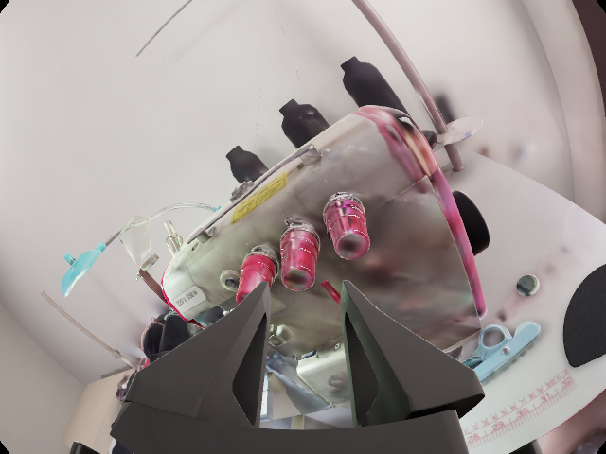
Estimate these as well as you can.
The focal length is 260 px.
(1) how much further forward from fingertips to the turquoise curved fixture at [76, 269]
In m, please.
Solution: 0.058 m
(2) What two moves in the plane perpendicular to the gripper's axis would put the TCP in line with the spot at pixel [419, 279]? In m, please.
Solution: right by 0.091 m / down by 0.043 m
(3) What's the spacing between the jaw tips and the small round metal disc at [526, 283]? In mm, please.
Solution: 276 mm
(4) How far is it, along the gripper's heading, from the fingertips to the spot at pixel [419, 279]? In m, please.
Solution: 0.055 m
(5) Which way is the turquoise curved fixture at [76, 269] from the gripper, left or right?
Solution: left
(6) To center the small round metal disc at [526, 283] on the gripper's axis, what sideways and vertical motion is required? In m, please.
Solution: right by 0.257 m / down by 0.075 m
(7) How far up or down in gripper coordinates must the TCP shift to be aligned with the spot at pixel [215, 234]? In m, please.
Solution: down by 0.016 m
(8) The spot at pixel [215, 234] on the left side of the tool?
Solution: yep
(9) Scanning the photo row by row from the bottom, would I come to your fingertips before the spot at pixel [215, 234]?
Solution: yep
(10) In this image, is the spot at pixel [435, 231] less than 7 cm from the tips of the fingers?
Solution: nope
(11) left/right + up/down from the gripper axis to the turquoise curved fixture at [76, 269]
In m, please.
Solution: left by 0.239 m / down by 0.048 m
